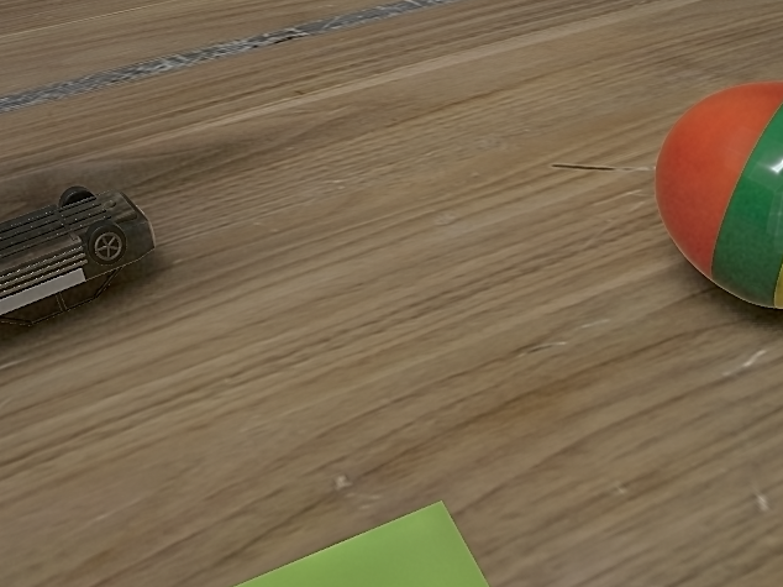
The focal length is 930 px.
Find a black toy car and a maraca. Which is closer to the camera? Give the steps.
Black toy car: at (45, 257), depth ≈ 26.2 cm
Maraca: at (725, 192), depth ≈ 23.1 cm
Comparison: 23.1 < 26.2
Answer: maraca
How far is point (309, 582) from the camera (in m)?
0.129
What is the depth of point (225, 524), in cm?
20.5
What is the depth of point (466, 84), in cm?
40.1
